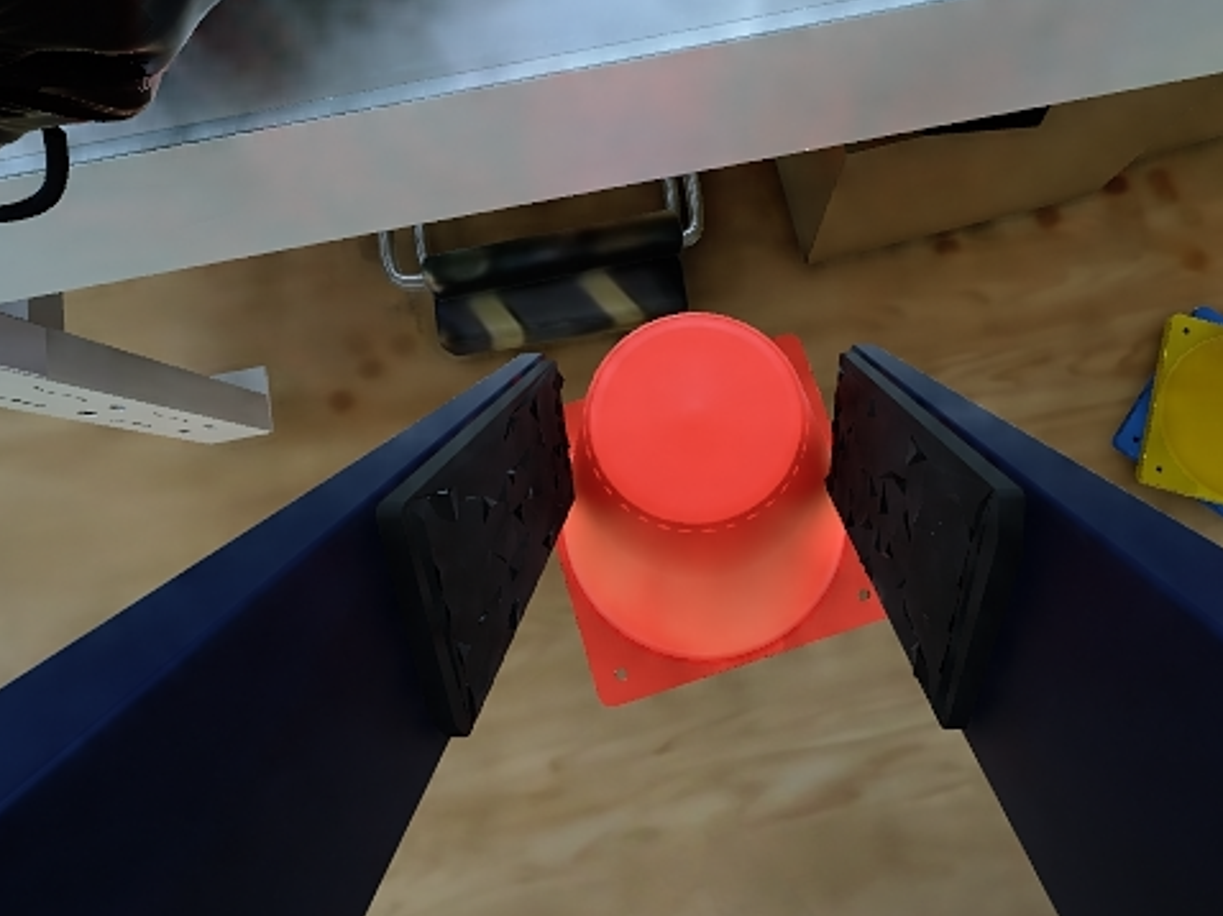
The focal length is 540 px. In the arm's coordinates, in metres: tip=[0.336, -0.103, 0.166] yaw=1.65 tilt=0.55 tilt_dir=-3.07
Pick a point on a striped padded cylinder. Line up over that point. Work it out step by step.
Striped padded cylinder: at (484, 287)
Spot straight below the gripper: (702, 493)
Gap right in the image ≈ -0.150 m
Gap up in the image ≈ 0.160 m
Image right, in the arm's axes = (cos(yaw), sin(yaw)) = (cos(1.65), sin(1.65)) = (-0.079, 0.997)
Image up, in the arm's axes = (-sin(yaw), cos(yaw)) = (-0.997, -0.079)
Move = gap right * image right + gap up * image up = -0.150 * (-0.079, 0.997) + 0.160 * (-0.997, -0.079) = (-0.148, -0.162) m
Goal = tip + move = (0.336, -0.103) + (-0.148, -0.162) = (0.188, -0.265) m
Distance to move = sqrt((-0.148)^2 + (-0.162)^2) = 0.219 m
Lined up before moving (within 0.02 m)? 0.219 >= 0.02, so no
